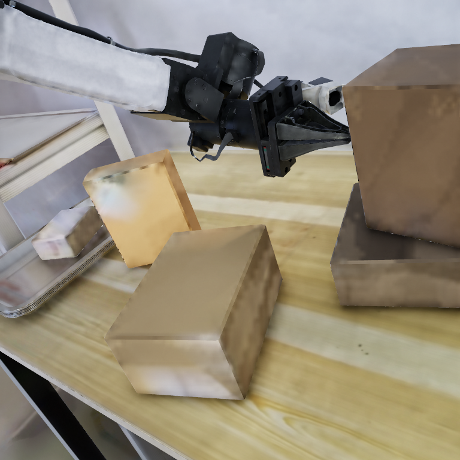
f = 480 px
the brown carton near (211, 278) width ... 0.147 metres
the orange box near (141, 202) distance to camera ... 0.659 metres
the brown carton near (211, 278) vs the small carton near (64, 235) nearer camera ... the brown carton
